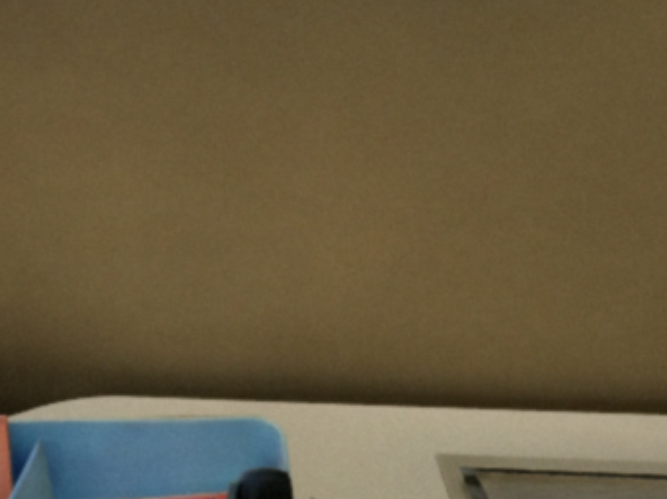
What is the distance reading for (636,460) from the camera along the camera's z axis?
35.9cm

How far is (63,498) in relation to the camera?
0.210m

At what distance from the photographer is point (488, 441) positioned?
0.364 metres

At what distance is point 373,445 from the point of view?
34.9 cm

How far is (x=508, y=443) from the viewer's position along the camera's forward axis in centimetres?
36.4

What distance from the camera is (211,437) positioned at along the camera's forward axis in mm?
212

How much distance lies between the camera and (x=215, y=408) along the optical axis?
36.7 cm

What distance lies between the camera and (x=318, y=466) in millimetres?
326
